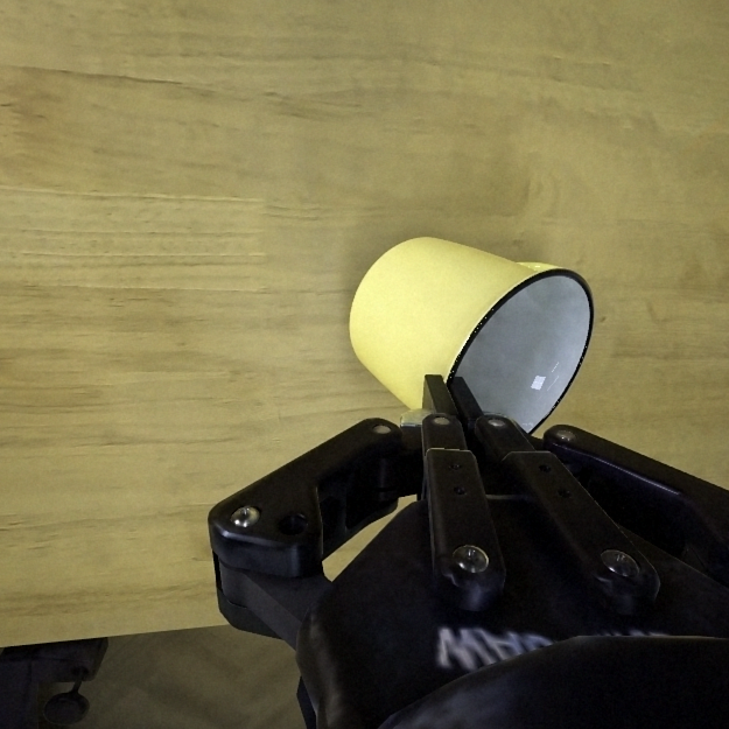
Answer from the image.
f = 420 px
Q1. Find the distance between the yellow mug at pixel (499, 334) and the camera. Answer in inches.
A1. 9.6 inches

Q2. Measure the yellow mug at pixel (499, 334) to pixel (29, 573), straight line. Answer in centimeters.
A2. 35.5 centimeters

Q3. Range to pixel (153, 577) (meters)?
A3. 0.312 meters

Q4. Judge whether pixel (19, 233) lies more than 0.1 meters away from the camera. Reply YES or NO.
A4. YES

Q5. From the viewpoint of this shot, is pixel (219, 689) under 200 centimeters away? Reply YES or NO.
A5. YES

